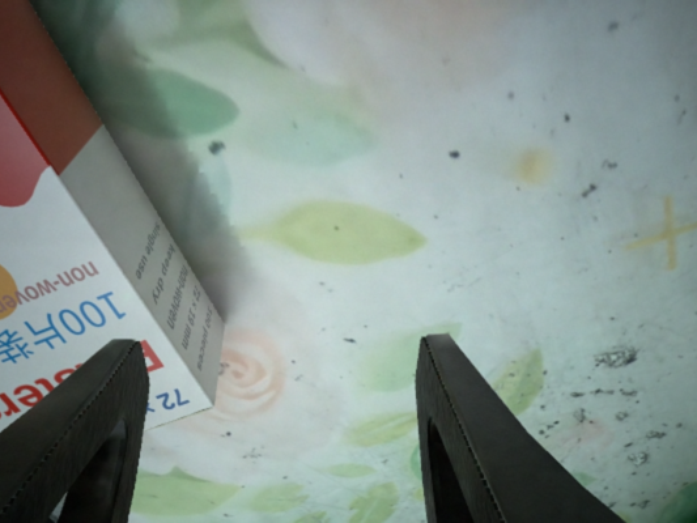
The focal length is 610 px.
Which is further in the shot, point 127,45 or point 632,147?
point 632,147

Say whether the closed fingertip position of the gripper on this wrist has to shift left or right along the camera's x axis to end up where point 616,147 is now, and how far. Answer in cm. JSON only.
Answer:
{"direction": "right", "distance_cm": 10.3}

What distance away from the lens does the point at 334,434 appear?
0.269m

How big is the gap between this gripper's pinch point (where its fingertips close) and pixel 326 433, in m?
0.171

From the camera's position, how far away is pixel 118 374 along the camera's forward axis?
92mm

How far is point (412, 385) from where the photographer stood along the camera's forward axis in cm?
25.8

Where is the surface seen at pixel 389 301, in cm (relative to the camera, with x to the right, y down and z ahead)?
(1.6, 1.5, 23.4)

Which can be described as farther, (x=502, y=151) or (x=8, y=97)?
(x=502, y=151)

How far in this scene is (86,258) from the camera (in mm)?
161

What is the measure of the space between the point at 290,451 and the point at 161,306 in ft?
0.396

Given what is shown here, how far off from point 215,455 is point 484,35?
0.664 feet

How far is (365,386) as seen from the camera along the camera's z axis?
0.841 ft

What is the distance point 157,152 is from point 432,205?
0.094 meters

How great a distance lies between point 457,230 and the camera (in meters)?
0.221

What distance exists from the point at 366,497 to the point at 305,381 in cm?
8.2

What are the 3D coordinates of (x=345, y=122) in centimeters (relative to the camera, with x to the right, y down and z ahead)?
(-0.1, -4.5, 19.6)

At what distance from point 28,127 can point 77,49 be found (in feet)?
0.147

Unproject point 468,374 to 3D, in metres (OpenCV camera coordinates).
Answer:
(0.018, 0.017, 0.091)

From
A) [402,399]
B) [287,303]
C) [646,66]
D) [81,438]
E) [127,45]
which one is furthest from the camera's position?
[402,399]

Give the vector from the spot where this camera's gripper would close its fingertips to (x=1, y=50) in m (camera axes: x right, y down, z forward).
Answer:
(-0.072, -0.069, 0.036)

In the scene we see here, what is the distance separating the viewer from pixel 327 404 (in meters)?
0.260

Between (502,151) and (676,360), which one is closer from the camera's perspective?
(502,151)

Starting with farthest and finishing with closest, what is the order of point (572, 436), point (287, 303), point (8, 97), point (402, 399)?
point (572, 436) → point (402, 399) → point (287, 303) → point (8, 97)

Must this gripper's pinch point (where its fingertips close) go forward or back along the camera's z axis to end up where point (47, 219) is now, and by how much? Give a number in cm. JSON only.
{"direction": "forward", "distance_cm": 4.7}

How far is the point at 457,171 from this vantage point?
209mm

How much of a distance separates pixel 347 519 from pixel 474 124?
204mm

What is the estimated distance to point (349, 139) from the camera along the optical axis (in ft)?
0.652
